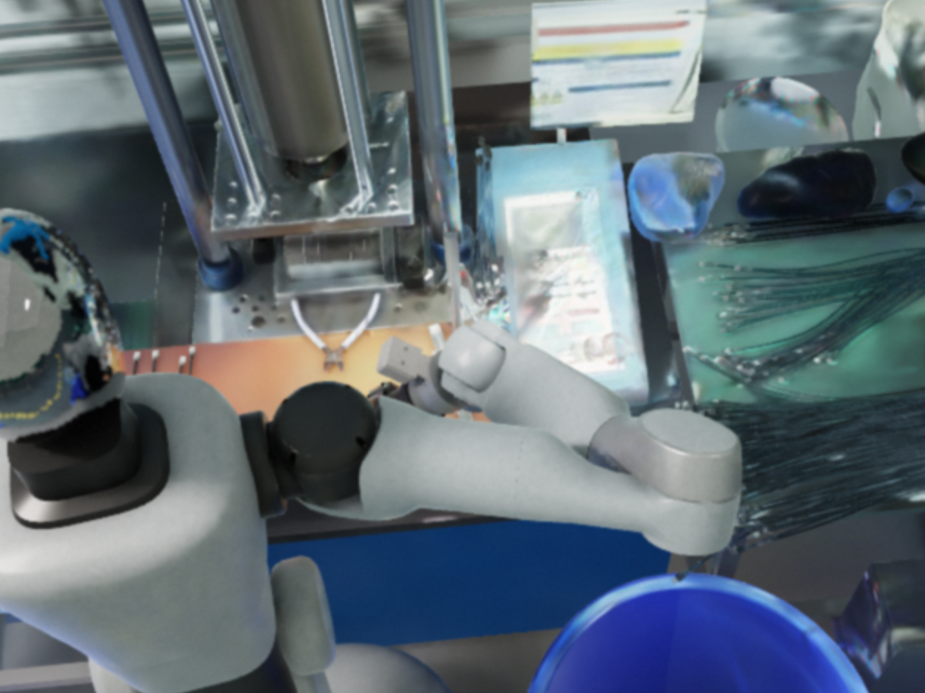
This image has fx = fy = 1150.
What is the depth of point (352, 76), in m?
1.37
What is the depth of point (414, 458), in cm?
106.3
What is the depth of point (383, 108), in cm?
162.7
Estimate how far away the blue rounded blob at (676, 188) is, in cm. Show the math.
Actual span: about 14.5 cm
Edges: (676, 152), (676, 240)
Apparent span = 240 - 152 = 88 px
Depth = focal length * actual span / apparent span = 1150 * 14.5 / 88 = 189.5 cm
